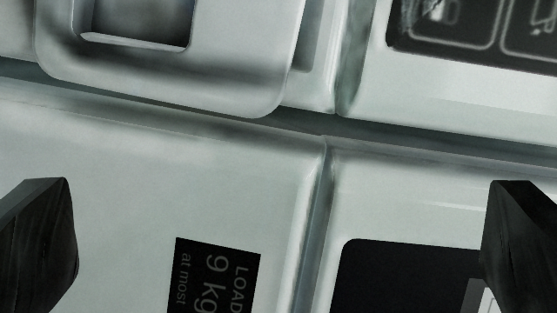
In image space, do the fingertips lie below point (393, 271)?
No.

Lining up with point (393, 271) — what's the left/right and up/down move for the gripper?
Move 4.7 centimeters right and 7.4 centimeters down.

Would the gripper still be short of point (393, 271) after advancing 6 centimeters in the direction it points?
Yes

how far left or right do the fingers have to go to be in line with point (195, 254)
Should be 3.4 centimeters left.

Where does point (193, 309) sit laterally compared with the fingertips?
3.6 centimeters left, more or less.

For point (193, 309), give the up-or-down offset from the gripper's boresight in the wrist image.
Estimate: 9.3 centimeters down.

